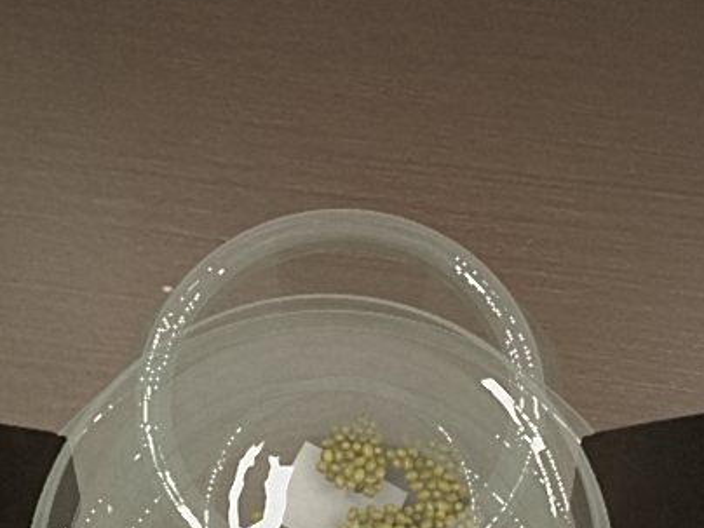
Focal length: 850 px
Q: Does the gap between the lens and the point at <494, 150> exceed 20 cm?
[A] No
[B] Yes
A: [B]
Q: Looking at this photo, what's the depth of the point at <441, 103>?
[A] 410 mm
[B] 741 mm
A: [A]
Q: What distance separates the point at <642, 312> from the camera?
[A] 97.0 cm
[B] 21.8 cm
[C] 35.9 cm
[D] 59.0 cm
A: [C]
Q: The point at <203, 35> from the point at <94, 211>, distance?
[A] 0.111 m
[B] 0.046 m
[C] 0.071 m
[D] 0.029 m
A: [A]
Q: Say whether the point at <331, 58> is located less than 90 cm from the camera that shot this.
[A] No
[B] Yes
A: [B]
